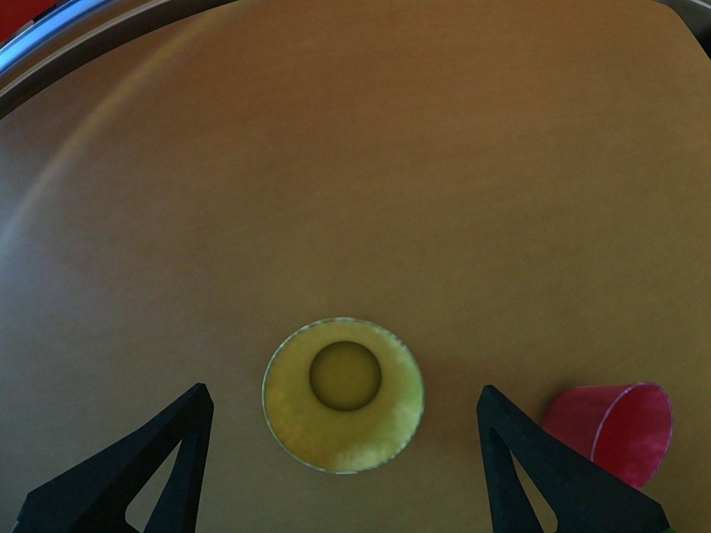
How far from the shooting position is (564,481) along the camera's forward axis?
61 millimetres

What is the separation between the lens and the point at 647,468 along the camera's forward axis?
153mm

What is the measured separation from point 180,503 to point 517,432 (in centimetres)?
10.8

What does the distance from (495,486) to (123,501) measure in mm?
109

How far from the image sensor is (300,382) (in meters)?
0.215

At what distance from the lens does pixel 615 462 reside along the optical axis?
0.180 metres

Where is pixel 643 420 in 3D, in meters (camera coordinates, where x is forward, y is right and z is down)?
(0.177, 0.203, 0.109)

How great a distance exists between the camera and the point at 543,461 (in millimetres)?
71

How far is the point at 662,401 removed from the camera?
160mm

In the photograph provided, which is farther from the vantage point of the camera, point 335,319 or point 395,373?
point 395,373

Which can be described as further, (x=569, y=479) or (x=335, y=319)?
(x=335, y=319)

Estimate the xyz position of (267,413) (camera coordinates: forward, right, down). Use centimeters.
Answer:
(15.4, -4.1, 6.9)

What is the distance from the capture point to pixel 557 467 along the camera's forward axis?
0.219 feet

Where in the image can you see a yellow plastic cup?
(339,413)

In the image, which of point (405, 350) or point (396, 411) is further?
point (396, 411)

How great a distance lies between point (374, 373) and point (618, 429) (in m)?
0.196

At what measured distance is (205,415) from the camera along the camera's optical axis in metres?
0.113

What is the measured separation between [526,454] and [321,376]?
0.172m
